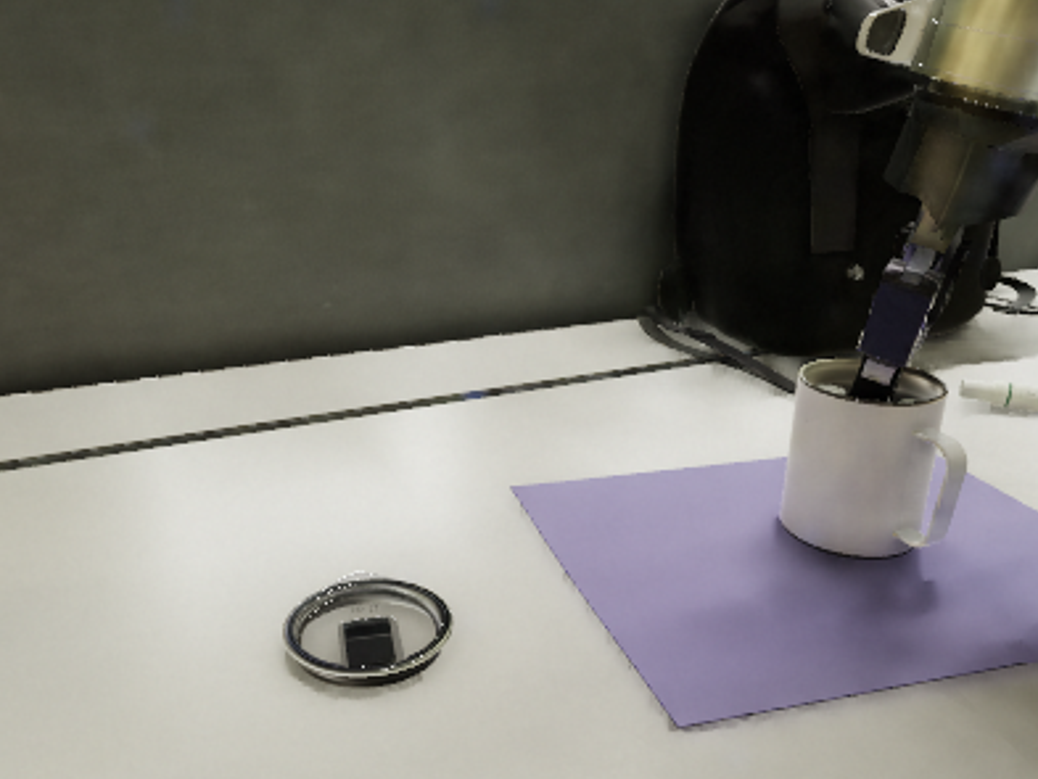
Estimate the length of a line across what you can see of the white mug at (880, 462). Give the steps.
Real size ≈ 9.9 cm
Opposite edges: (789, 450), (966, 474)
Apparent size = √((966 - 789)² + (474 - 450)²) = 179 px
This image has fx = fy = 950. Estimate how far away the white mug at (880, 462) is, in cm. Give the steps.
Distance = focal length · real size / apparent size = 950 · 9.9 / 179 = 52.5 cm
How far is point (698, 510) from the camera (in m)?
0.623
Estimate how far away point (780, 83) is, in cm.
91.2
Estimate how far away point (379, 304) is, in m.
0.956
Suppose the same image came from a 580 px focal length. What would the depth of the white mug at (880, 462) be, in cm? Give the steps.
Distance = focal length · real size / apparent size = 580 · 9.9 / 179 = 32.1 cm
